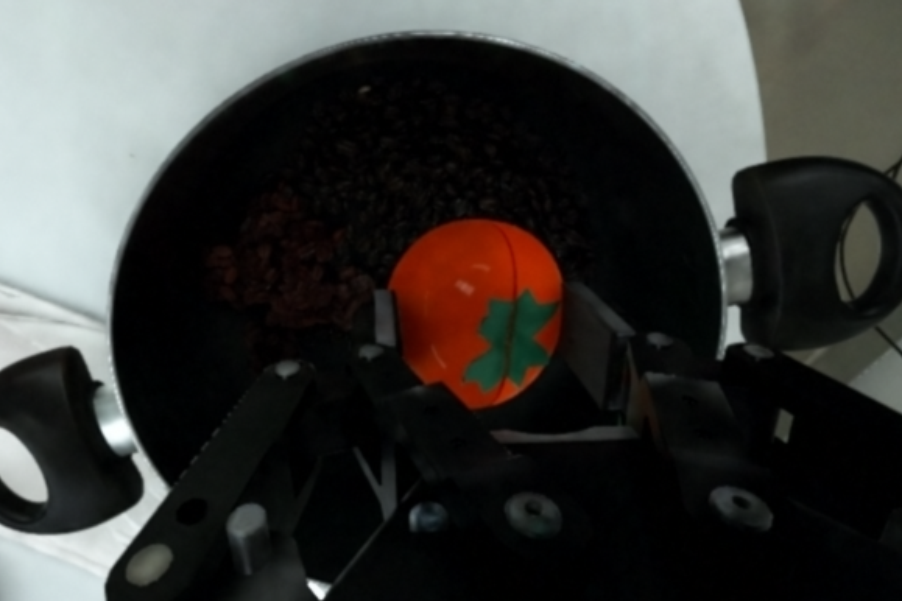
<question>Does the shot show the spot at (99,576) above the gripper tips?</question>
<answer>no</answer>
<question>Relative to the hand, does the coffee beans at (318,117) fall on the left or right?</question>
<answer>left</answer>
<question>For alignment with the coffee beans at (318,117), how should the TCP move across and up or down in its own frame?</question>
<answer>5.8 centimetres to the left; 5.0 centimetres up</answer>
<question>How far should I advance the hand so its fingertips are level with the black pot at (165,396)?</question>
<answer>5.5 centimetres</answer>
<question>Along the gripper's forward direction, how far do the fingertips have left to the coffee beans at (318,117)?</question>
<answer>12.5 centimetres</answer>
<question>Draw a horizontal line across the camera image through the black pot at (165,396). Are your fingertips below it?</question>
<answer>no</answer>
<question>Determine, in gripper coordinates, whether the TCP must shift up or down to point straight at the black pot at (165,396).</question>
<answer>down</answer>
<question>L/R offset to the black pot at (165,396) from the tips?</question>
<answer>12.7 centimetres to the left</answer>
